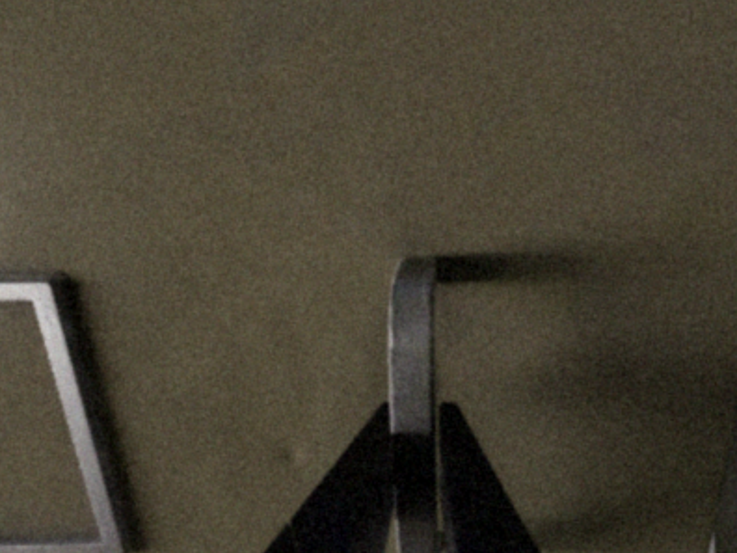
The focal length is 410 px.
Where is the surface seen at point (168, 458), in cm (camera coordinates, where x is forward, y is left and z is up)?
(13.0, 5.5, -5.4)

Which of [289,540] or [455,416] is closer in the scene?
[289,540]

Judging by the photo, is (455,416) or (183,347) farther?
(183,347)

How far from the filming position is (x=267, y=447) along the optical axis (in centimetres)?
12.4

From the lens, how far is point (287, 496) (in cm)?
12.7

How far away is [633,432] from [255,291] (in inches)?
4.49

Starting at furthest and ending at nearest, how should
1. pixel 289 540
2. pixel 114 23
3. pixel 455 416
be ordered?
pixel 114 23
pixel 455 416
pixel 289 540

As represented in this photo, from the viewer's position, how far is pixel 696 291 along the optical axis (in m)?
0.094

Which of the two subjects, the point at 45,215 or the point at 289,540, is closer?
the point at 289,540

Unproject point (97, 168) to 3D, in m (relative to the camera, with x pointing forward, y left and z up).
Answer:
(0.115, 0.061, 0.025)

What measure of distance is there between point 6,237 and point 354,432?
100mm

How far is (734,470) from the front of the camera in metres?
0.315

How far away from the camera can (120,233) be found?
0.117 metres

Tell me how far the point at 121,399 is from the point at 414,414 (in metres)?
0.089

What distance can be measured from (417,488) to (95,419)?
9.6cm

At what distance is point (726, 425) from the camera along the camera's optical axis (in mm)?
99

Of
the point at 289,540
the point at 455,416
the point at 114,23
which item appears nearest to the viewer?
the point at 289,540

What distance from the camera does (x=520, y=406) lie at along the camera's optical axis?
109mm

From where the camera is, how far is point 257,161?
10.7 cm

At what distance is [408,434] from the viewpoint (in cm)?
8.1

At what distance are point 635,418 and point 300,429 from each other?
9.7 cm

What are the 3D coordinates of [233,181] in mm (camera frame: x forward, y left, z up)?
(109, 30, 22)

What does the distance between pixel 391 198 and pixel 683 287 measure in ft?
0.264
